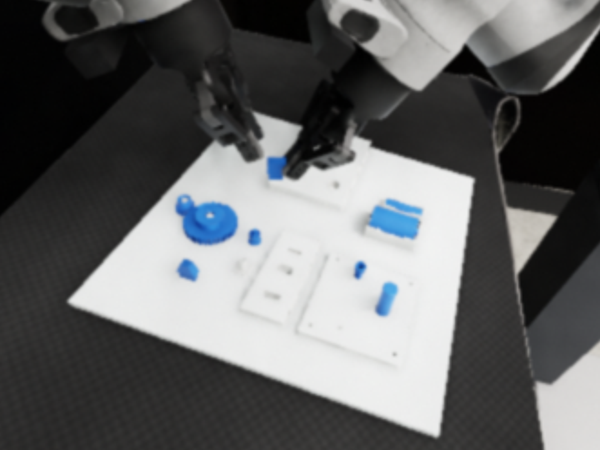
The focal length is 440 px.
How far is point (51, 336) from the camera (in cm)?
41.8
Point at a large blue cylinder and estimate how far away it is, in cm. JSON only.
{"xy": [408, 227], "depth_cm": 53.9}
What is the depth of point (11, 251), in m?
0.471
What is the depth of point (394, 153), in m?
0.698
